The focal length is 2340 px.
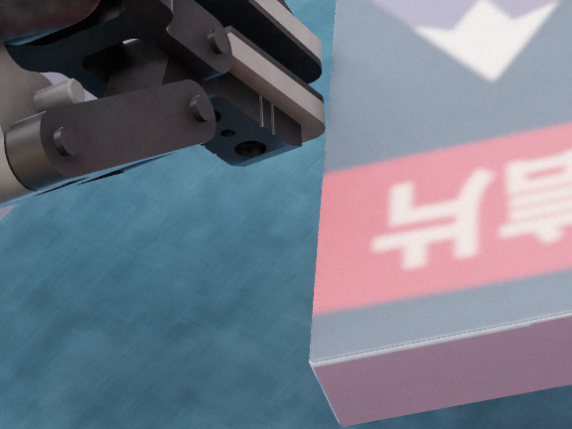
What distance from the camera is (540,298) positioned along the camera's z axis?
41.4cm

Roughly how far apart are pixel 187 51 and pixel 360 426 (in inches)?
5.56

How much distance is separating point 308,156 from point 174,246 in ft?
0.14

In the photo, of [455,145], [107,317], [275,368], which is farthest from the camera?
[107,317]

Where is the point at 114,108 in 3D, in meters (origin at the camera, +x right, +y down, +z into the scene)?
(-0.030, -0.018, 0.404)

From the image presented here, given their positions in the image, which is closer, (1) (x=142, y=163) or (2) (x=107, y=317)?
(1) (x=142, y=163)

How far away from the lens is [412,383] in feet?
1.39

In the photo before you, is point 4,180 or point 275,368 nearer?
point 4,180

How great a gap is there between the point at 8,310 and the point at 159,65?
8.00 inches

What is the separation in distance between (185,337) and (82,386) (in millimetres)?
29

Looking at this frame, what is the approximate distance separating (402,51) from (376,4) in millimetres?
19

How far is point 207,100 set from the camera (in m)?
0.43

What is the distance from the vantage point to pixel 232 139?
0.46 m

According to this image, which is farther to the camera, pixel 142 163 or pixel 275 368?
pixel 275 368

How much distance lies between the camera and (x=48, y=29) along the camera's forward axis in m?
0.41

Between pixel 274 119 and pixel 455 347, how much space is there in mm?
72

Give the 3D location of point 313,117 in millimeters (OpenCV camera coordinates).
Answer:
(6, -20, 472)

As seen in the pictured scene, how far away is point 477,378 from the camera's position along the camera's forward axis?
1.384 feet

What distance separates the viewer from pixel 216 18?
1.530 feet

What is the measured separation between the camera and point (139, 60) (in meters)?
0.44

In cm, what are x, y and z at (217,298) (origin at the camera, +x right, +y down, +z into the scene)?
(-1.7, 2.1, 59.6)

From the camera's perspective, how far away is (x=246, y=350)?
578 millimetres

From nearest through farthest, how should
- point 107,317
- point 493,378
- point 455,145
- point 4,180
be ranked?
1. point 4,180
2. point 493,378
3. point 455,145
4. point 107,317
